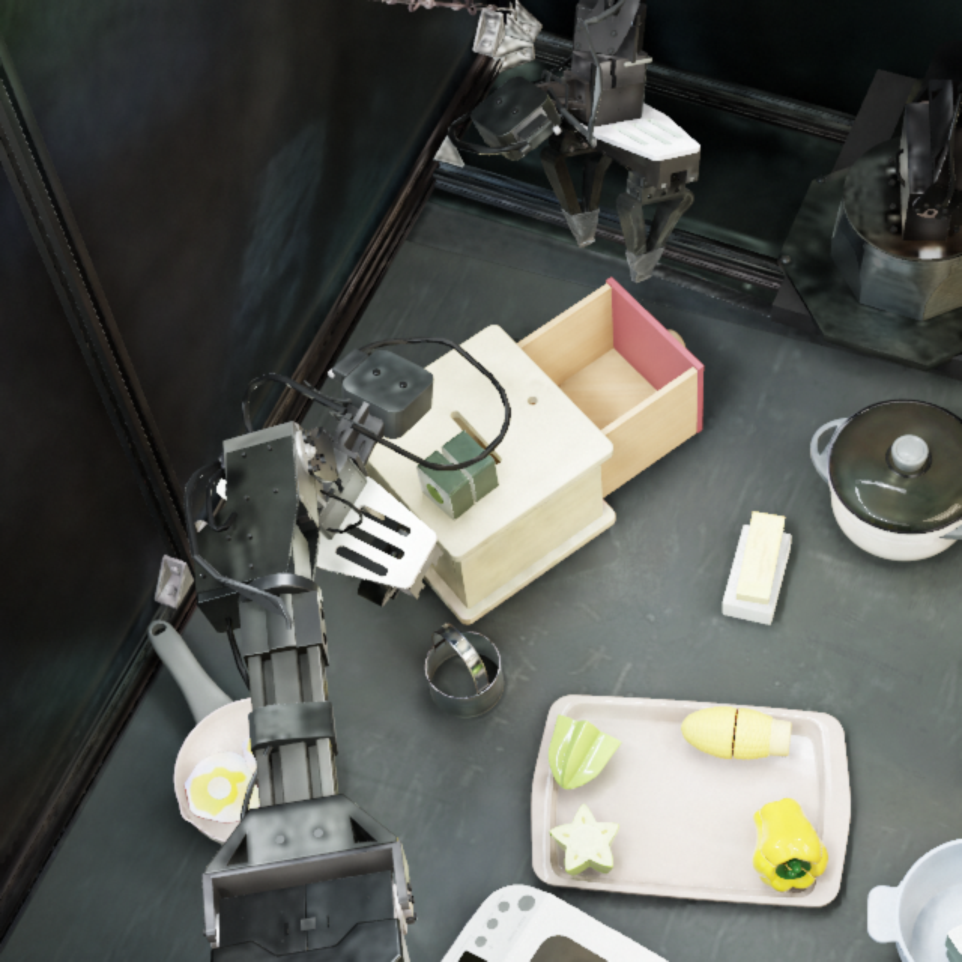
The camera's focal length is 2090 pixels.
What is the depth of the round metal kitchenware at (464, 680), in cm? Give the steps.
Real span ≈ 6.5 cm
Endpoints: (464, 631), (464, 718)
Apparent span = 718 - 631 = 87 px
Distance = focal length × real span / apparent span = 2090 × 6.5 / 87 = 156.1 cm
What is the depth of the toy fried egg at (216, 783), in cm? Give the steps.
Real span ≈ 5.1 cm
Endpoints: (207, 819), (225, 751)
Apparent span = √((225 - 207)² + (819 - 751)²) = 70 px
Distance = focal length × real span / apparent span = 2090 × 5.1 / 70 = 152.3 cm
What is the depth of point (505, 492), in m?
1.531
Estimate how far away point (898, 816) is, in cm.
149.1
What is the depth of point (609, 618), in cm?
159.4
